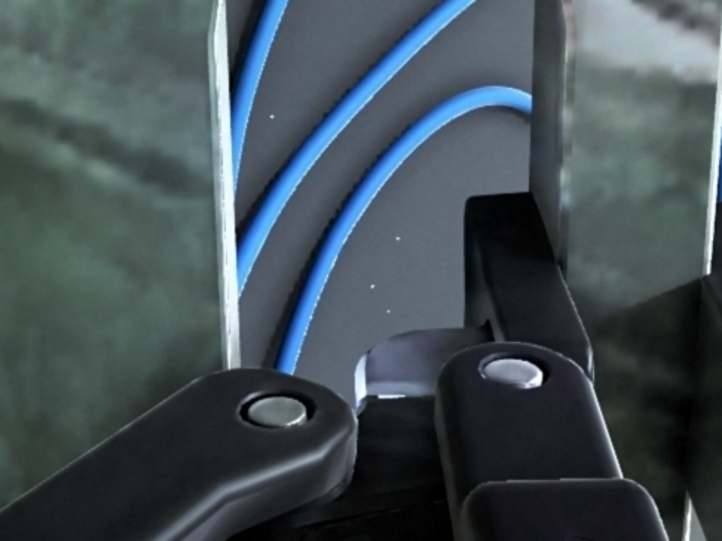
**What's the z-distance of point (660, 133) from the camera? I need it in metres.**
0.147

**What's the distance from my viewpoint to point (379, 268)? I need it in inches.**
21.6

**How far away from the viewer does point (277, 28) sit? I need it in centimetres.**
47.2

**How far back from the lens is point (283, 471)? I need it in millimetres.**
116

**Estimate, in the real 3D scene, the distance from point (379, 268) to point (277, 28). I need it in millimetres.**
106

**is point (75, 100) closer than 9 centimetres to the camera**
No.

